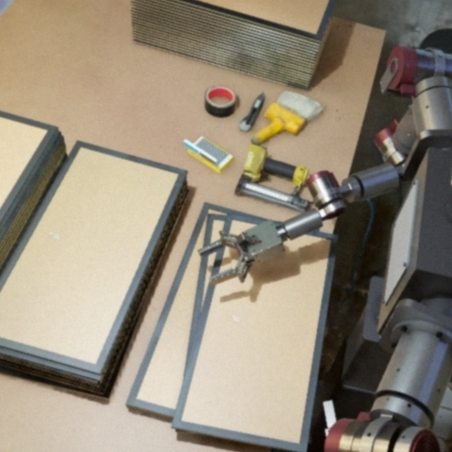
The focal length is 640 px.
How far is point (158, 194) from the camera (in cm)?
166.8
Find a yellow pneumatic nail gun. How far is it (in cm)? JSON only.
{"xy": [250, 174], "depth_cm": 183.5}
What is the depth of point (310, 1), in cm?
197.5
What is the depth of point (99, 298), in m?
1.502
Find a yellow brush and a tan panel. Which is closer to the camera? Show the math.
Yellow brush: at (285, 111), depth: about 199.2 cm
Tan panel: at (159, 399), depth: about 148.6 cm
Comparison: 148.6 < 199.2
Closer to the camera: tan panel
